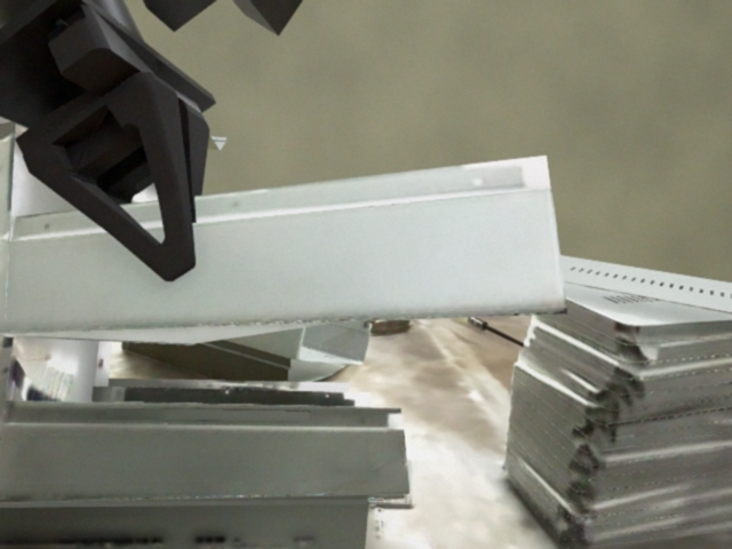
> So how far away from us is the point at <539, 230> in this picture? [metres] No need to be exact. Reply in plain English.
The camera is 0.20 m from the point at <539, 230>.
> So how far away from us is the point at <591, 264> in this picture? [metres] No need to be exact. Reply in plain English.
The camera is 0.48 m from the point at <591, 264>.
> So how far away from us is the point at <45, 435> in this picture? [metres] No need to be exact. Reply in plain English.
The camera is 0.34 m from the point at <45, 435>.
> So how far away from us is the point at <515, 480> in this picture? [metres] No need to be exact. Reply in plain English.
The camera is 0.51 m from the point at <515, 480>.
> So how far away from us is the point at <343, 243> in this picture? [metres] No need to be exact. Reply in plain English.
The camera is 0.22 m from the point at <343, 243>.
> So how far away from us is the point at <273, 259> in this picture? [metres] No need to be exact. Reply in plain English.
The camera is 0.22 m from the point at <273, 259>.
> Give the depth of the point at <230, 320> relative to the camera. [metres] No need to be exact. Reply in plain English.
0.23 m from the camera.
